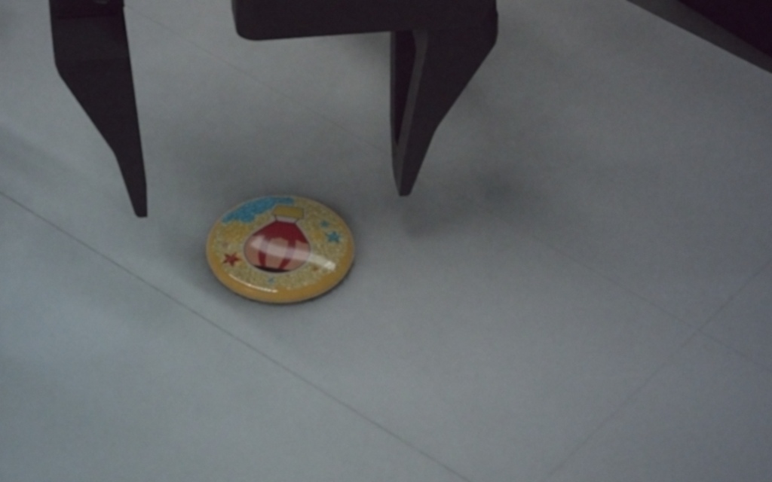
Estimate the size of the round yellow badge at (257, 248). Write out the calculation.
Physical span ≈ 4.4 cm
Endpoints: (206, 248), (353, 248)
Span in pixels = 353 - 206 = 147 px
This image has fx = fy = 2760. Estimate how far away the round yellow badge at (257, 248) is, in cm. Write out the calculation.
Distance = focal length × physical span / span in pixels = 2760 × 4.4 / 147 = 82.6 cm
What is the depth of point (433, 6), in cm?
74.4
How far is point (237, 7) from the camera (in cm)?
73.7
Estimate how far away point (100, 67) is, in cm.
73.7
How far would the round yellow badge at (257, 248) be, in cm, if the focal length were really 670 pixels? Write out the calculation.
Distance = focal length × physical span / span in pixels = 670 × 4.4 / 147 = 20.1 cm
